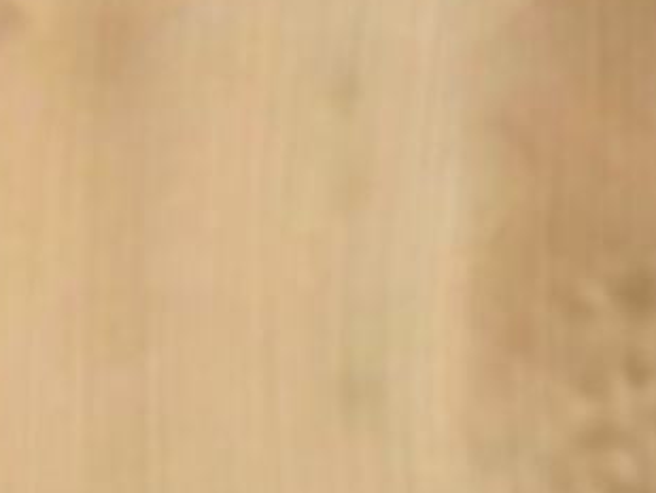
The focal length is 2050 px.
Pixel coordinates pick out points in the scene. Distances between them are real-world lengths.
**Question:** Please compute the straight-line distance between the spot at (192, 226) and the spot at (378, 132).
**Answer:** The actual distance between the spot at (192, 226) and the spot at (378, 132) is close to 17 millimeters.

**Question:** What's the z-distance of the spot at (24, 249) from the camera?
**Answer:** The depth of the spot at (24, 249) is 147 millimeters.

**Question:** what depth is the spot at (378, 132) at
**Answer:** The camera depth at the spot at (378, 132) is 158 millimeters.

**Question:** How far does the camera sit from the spot at (45, 298)?
**Answer:** In camera coordinates, the spot at (45, 298) has a depth of 147 millimeters.

